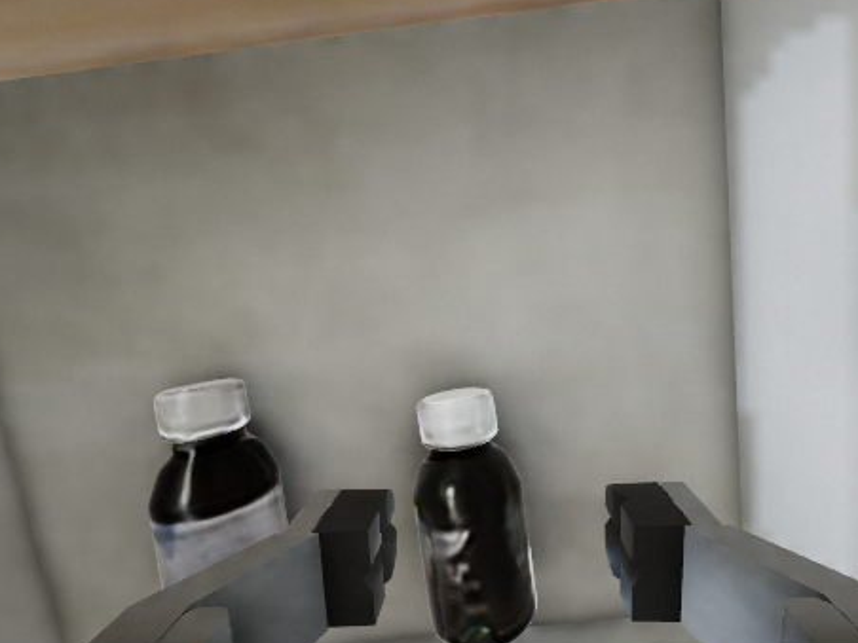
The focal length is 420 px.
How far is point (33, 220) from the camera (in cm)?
18.3
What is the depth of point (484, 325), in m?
0.187
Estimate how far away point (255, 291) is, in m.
0.186
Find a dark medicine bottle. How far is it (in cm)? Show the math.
Position in the image: (456, 503)
Edge pixels: (421, 555), (529, 539)
Size in pixels = sqrt((529 - 421)^2 + (555 - 539)^2) = 109 px
Physical size: about 4.3 cm
Depth = focal length * physical size / size in pixels = 420 * 4.3 / 109 = 16.6 cm
